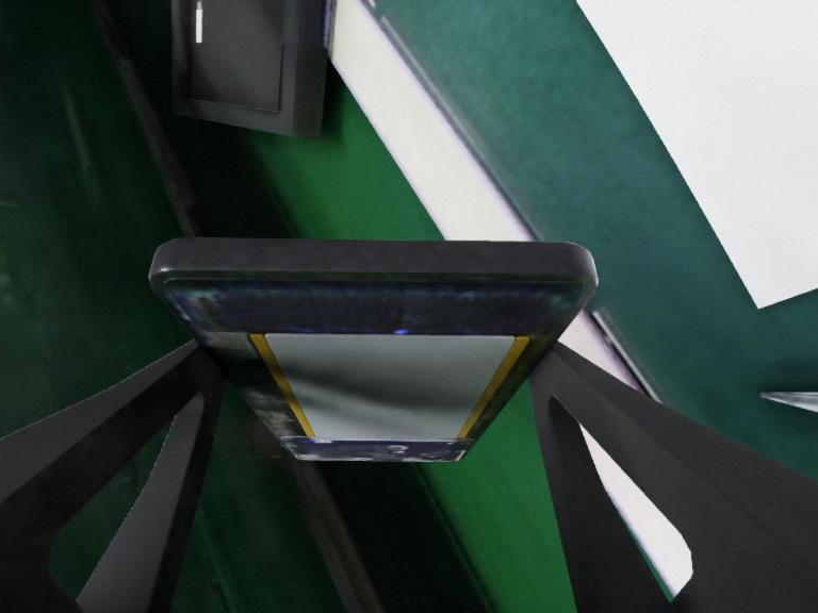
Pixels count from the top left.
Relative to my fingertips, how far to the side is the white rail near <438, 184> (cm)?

right: 3.4 cm

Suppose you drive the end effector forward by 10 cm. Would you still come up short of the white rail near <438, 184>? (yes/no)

yes

